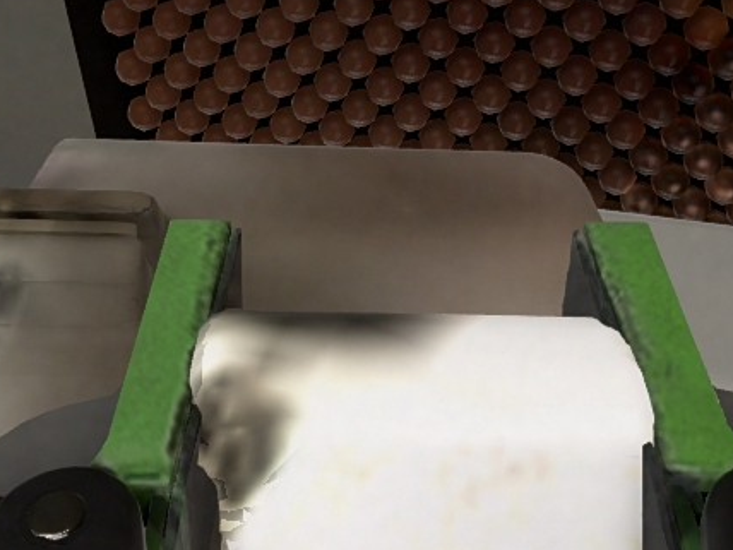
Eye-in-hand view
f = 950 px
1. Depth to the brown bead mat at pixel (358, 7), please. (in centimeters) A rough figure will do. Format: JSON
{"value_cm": 42}
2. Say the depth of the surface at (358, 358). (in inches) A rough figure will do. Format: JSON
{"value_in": 3}
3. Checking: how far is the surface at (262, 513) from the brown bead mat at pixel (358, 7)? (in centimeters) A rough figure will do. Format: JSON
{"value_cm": 37}
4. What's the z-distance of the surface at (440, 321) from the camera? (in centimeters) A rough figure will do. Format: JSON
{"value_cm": 9}
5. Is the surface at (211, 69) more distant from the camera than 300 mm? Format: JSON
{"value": true}
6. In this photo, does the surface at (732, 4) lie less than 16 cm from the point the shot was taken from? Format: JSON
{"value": false}
